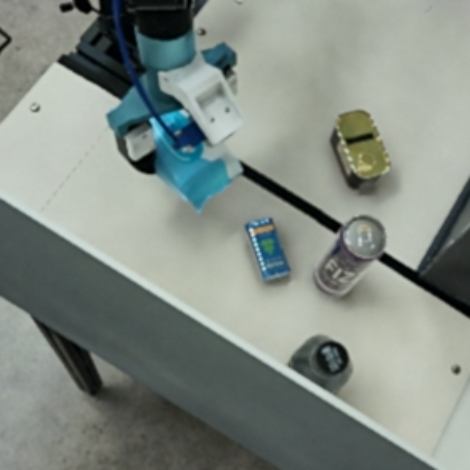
width across the slim purple drink can at (329, 279) (inches):
2.1
the meat can at (355, 166) longest dimension (inches):
4.3
the meat can at (355, 166) physical width (inches):
2.7
